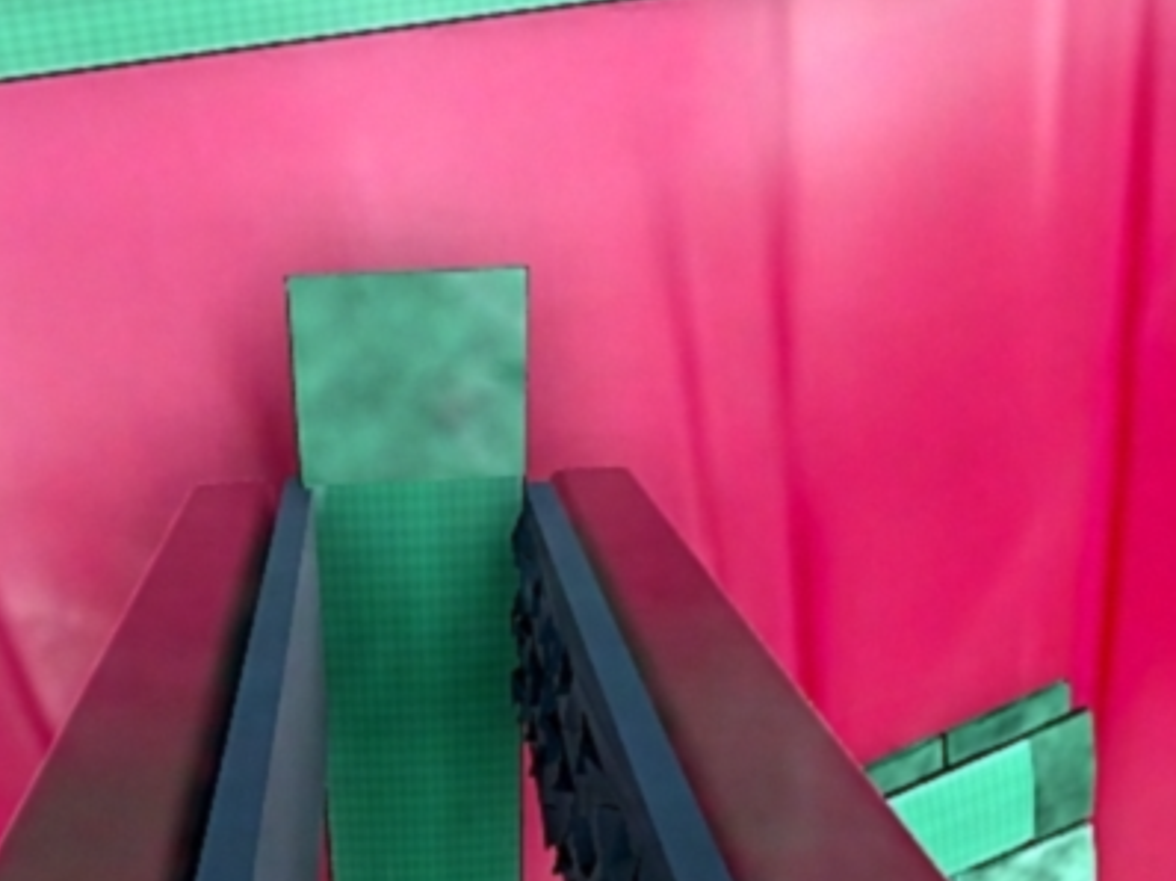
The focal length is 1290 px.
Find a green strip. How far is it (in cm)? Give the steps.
Location: (426, 876)
Edges: (327, 866), (522, 866)
Apparent size = 522 - 327 = 195 px
True size ≈ 1.6 cm
Distance = focal length · true size / apparent size = 1290 · 1.6 / 195 = 10.6 cm
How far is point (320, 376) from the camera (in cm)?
8.5
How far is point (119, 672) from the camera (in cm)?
6.2
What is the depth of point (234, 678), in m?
0.066
